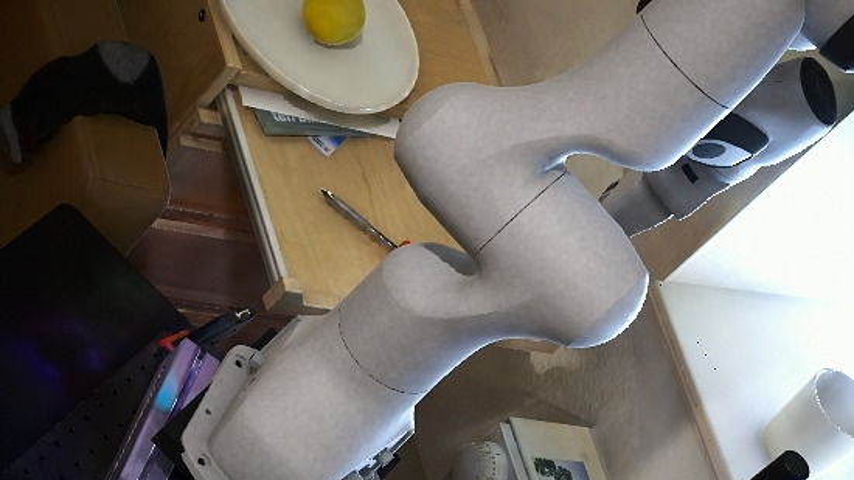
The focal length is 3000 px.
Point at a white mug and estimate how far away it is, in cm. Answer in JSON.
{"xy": [817, 429], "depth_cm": 317.7}
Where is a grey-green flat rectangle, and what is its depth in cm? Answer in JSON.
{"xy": [275, 128], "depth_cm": 317.0}
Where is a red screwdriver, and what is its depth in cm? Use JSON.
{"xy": [379, 235], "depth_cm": 315.5}
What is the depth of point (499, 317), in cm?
249.7
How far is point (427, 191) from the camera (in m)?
2.481
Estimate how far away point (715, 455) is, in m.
3.191
